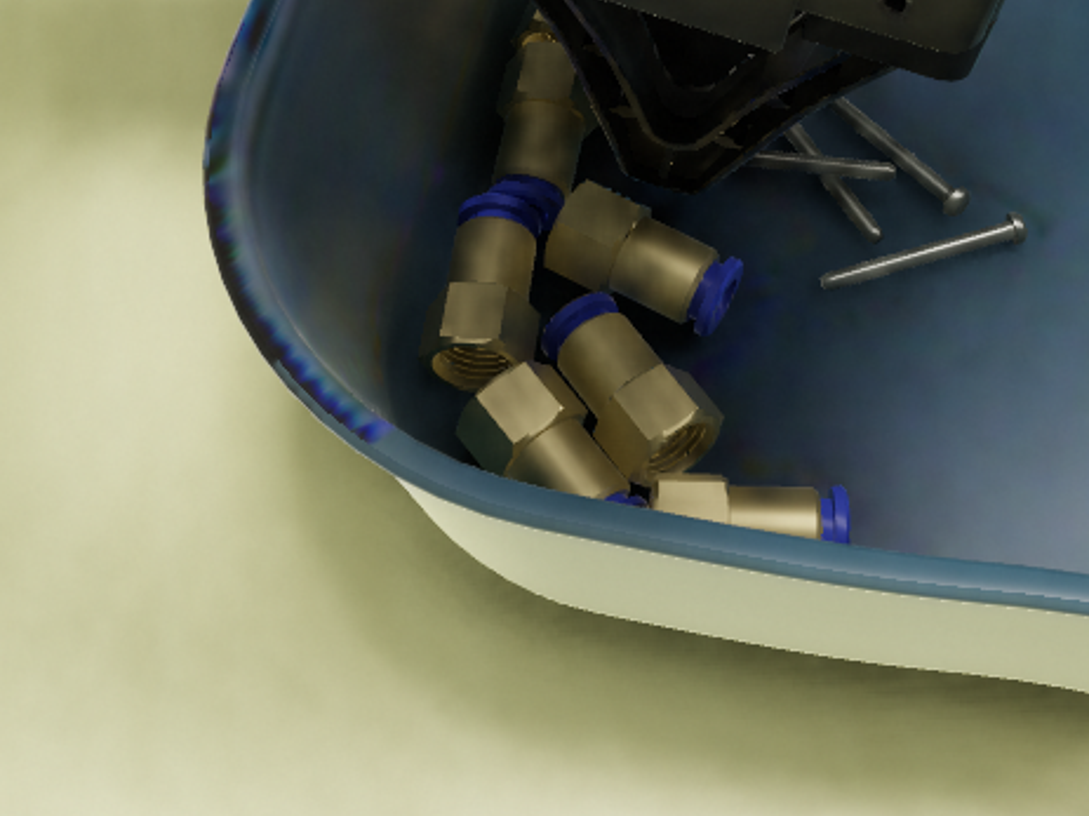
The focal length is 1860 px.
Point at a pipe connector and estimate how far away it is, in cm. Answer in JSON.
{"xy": [619, 250], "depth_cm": 27.2}
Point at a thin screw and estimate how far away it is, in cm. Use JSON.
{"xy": [850, 116], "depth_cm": 29.8}
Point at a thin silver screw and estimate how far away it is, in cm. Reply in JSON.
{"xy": [777, 163], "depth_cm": 29.1}
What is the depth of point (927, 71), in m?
0.210
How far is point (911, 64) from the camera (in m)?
0.210
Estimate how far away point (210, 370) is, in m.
0.276
